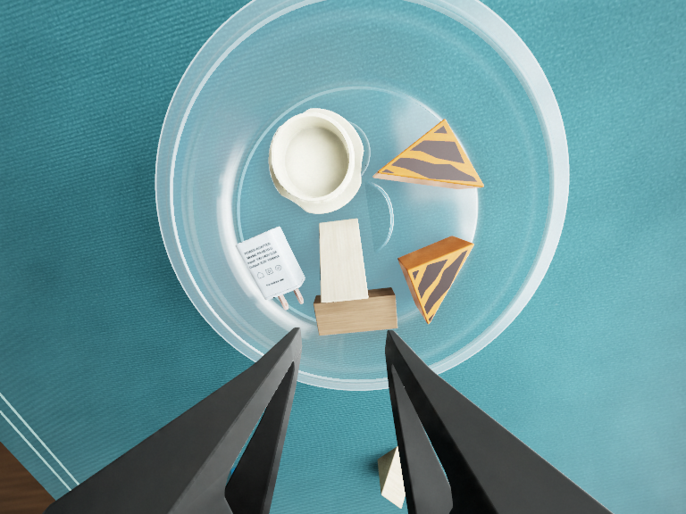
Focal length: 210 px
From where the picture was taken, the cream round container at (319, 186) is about 137 millimetres away.
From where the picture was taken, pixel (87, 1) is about 124 millimetres away.
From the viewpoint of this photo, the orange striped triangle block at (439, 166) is 112 millimetres away.
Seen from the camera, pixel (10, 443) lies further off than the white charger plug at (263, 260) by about 92 millimetres.
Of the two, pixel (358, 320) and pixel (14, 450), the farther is pixel (14, 450).
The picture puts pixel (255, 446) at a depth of 74 millimetres.
